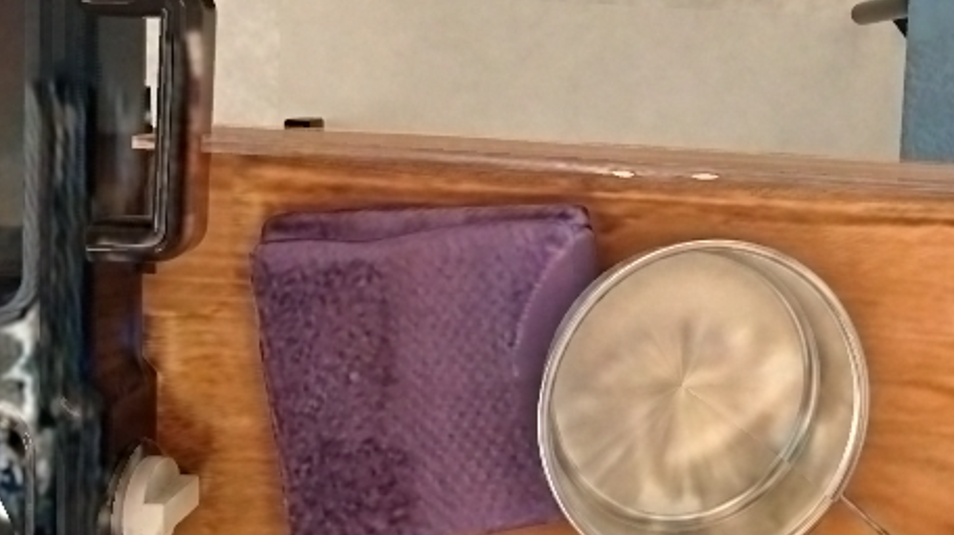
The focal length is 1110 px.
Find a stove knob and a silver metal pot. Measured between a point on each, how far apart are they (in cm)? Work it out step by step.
Stove knob: at (149, 519), depth ≈ 32.2 cm
Silver metal pot: at (754, 398), depth ≈ 34.4 cm
Difference in the image plane ≈ 18.1 cm
Depth difference = 34.4 − 32.2 = 2.2 cm
Distance = √(difference in the image plane² + depth difference²) = √(18.1² + 2.2²) = 18.2 cm
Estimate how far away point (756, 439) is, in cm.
34.5
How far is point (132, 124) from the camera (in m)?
0.34
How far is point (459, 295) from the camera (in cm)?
33.4
